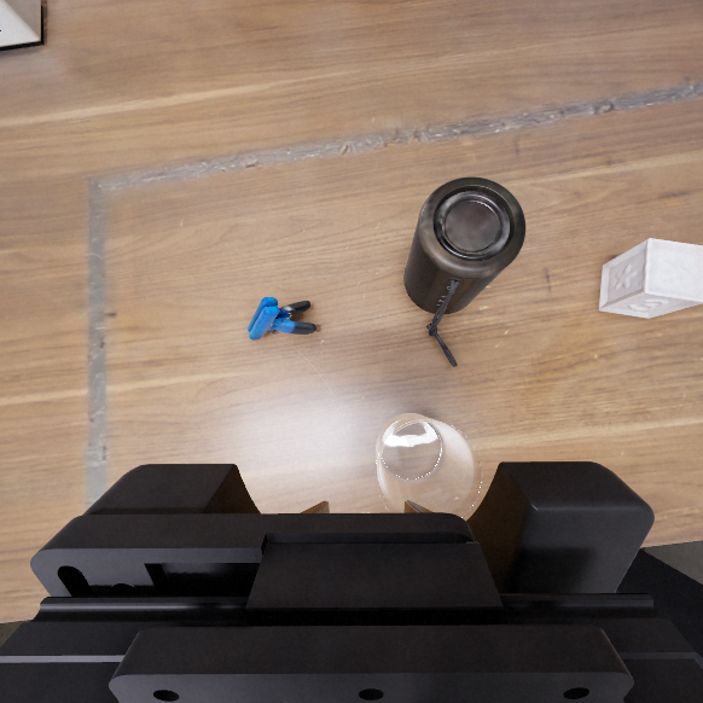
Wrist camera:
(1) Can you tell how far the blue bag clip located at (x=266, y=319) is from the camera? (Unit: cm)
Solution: 25.6
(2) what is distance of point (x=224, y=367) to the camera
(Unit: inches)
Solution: 12.3
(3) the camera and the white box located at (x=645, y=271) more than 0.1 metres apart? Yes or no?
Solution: yes
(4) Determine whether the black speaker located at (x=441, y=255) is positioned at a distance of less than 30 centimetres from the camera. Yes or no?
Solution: yes
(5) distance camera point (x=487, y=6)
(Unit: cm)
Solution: 35.9
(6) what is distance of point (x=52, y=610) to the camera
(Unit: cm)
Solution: 3.7
